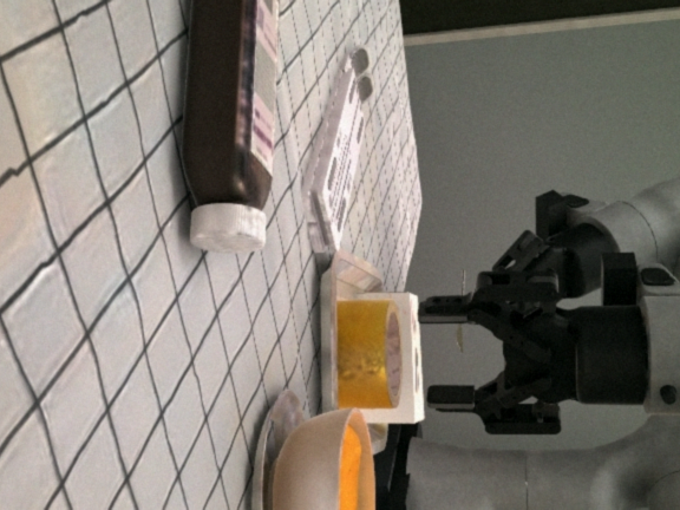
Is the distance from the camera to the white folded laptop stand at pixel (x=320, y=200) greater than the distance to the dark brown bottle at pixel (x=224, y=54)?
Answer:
yes
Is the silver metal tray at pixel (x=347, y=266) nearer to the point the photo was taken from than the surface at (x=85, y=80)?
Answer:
no
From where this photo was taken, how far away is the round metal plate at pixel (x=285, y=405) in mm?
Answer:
654 mm
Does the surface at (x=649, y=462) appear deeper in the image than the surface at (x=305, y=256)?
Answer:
yes
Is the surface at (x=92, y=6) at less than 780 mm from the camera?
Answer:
yes
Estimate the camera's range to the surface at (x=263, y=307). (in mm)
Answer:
626 mm
